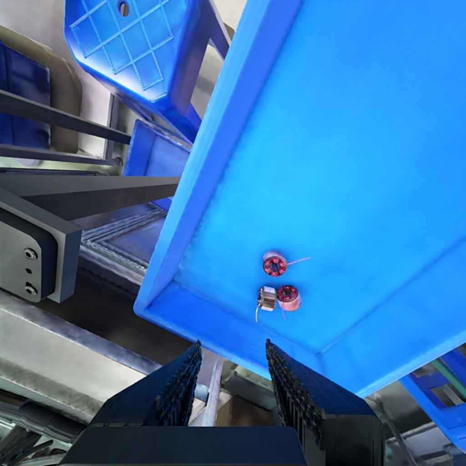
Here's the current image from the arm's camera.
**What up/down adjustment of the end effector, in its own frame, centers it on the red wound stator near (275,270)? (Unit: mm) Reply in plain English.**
Moving 38 mm up aligns it.

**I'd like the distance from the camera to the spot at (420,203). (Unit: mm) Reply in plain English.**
It's 197 mm away.

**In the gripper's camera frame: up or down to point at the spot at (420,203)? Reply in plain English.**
The answer is up.

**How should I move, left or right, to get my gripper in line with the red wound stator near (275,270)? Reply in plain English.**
Going by the photo, right.

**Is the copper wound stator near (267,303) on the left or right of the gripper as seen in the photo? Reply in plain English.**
Right for the copper wound stator near (267,303).

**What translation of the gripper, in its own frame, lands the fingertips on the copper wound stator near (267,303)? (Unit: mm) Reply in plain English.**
Shift 53 mm right, 14 mm down and 111 mm forward.

